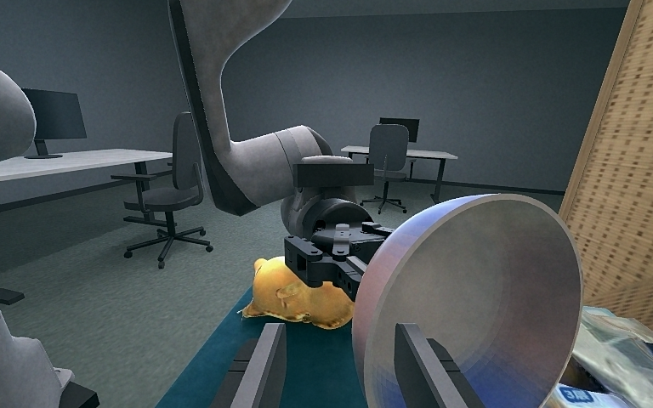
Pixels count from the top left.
What planar move lines the claw up with the spot at (503,279), no forward motion? right 10.1 centimetres, up 0.1 centimetres
The spot at (641,383) is the target. How far do I shift sideways and vertically to align? right 35.7 centimetres, down 17.9 centimetres
fingers to the spot at (280,314) how far 38.5 centimetres
Does the TCP fall short of the spot at (503,279) after 3.6 centimetres along its heading? Reply YES or NO. YES
What is the remaining forward travel for the fingers to reach the spot at (641,383)? 17.8 centimetres
